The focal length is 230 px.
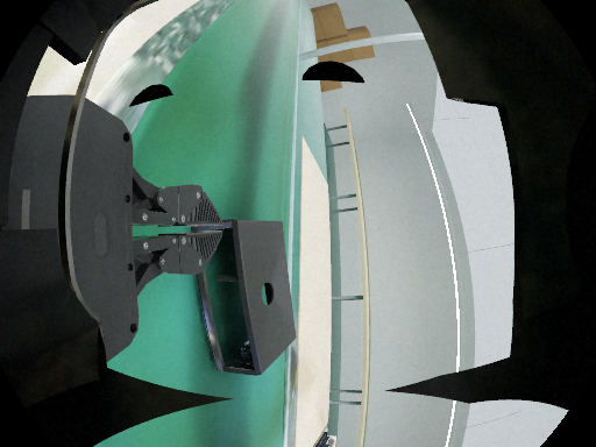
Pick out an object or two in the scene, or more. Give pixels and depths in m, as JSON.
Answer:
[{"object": "long tan board", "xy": [314, 222], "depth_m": 0.769}]

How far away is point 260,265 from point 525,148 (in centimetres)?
26.9

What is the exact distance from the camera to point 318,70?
1.7cm

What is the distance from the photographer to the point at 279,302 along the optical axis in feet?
0.977

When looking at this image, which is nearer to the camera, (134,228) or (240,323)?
(134,228)

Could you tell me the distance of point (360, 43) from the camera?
2.592 ft

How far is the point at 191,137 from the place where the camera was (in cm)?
27.0

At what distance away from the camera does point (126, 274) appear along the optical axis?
0.062m

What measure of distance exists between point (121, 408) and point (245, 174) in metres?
0.408

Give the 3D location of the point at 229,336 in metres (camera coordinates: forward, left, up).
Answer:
(0.294, 0.100, -0.167)

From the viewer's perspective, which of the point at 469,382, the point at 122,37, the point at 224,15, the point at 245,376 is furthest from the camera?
the point at 224,15

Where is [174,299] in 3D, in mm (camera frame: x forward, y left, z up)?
(218, 138, -85)

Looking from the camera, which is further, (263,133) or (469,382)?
(263,133)

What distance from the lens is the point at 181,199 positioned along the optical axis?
0.422ft

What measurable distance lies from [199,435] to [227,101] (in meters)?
0.523

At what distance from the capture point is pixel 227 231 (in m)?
0.331

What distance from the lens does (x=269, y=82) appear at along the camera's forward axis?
54.4 centimetres

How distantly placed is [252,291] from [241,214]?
163mm
